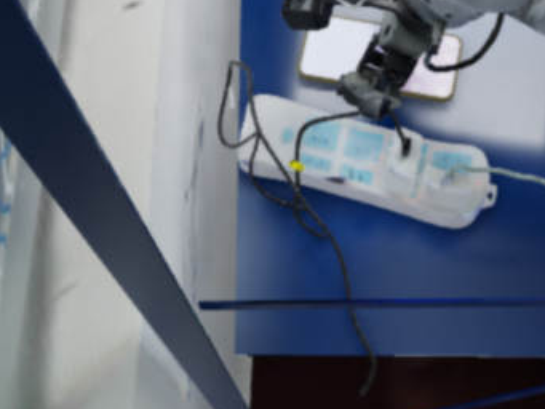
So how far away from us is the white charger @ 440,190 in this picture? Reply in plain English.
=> Depth: 98.0cm.
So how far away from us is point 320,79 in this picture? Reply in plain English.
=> Depth: 109.7cm.
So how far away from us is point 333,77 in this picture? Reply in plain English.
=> Depth: 109.6cm.
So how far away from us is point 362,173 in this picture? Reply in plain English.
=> Depth: 103.7cm.
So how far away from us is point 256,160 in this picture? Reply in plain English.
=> Depth: 104.7cm.
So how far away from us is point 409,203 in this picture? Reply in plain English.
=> Depth: 102.4cm.
